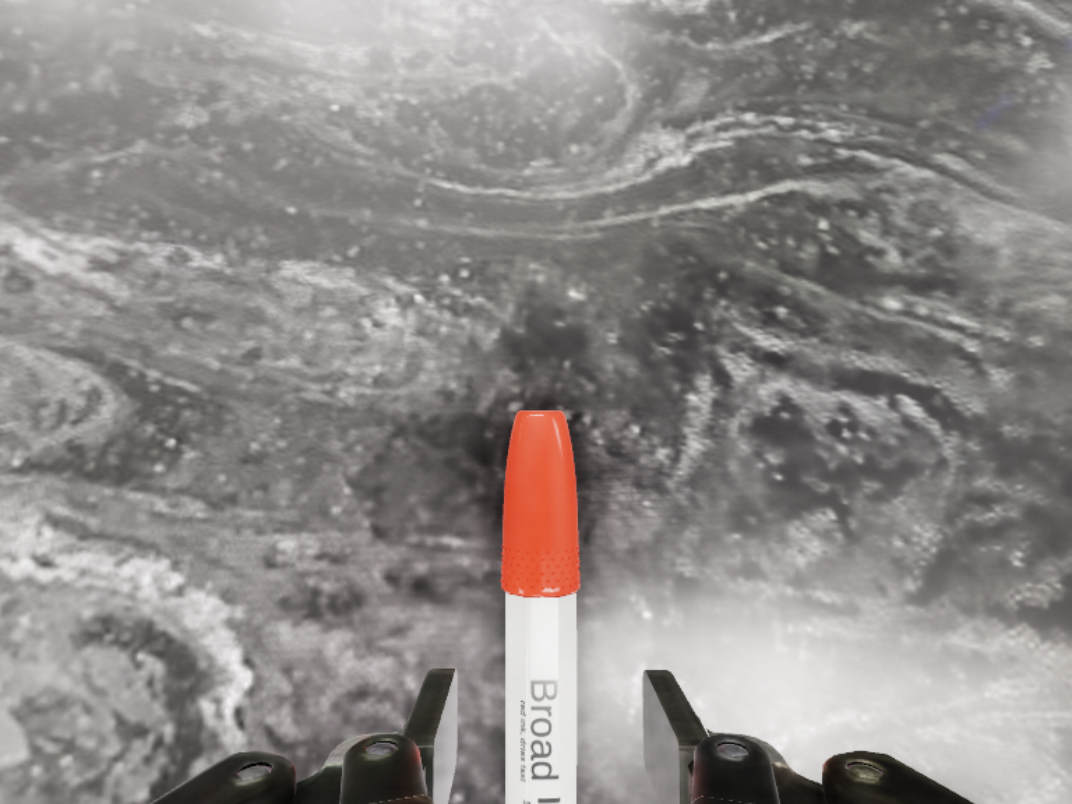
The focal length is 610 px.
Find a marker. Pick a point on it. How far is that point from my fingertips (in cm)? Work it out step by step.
Where the fingertips would meet: at (550, 707), depth ≈ 14.3 cm
Marker: at (552, 760), depth ≈ 16.5 cm
Forward = object depth - fingertip depth = 16.5 - 14.3 = 2.2 cm
Right of the fingertips ≈ 0.1 cm
Down from the fingertips ≈ 2.5 cm
Total distance = √(forward² + right² + down²) = √(2.2² + 0.1² + 2.5²) = 3.3 cm
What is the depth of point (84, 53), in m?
0.188
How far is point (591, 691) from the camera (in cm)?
18.0
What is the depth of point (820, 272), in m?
0.187
